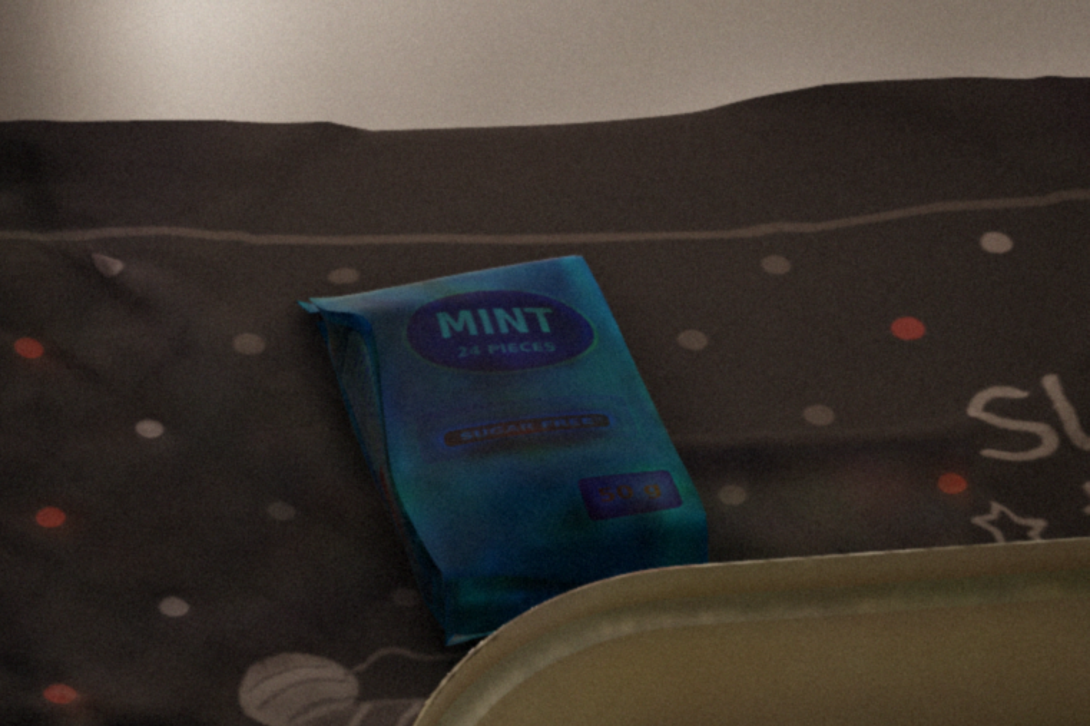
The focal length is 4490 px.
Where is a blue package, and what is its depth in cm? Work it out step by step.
Location: (556, 438)
Opposite edges: (376, 486), (640, 373)
Apparent span = √((640 - 376)² + (486 - 373)²) = 287 px
Actual span ≈ 8.1 cm
Depth = focal length · actual span / apparent span = 4490 · 8.1 / 287 = 126.7 cm
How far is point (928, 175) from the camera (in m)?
1.378
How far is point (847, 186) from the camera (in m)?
1.371
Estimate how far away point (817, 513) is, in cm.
125.5
